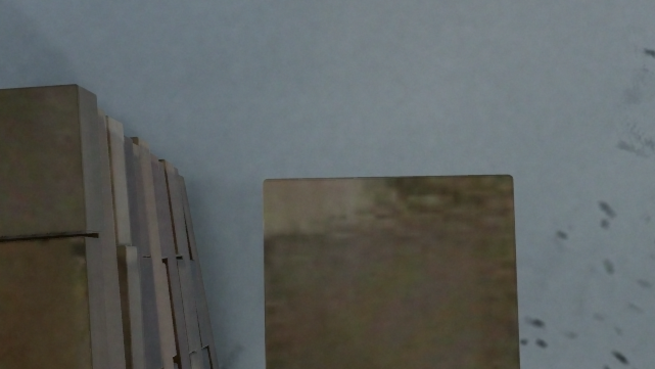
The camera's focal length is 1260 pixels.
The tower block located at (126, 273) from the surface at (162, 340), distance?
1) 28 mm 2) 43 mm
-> 2)
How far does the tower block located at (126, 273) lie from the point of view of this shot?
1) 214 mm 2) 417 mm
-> 1)
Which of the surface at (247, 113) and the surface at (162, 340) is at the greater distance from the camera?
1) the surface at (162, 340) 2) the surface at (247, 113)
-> 2)
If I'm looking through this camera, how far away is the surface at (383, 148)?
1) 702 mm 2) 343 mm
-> 2)
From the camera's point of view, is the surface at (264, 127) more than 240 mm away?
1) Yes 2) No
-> 1)
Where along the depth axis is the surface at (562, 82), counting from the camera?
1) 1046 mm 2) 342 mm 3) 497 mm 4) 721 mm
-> 2)
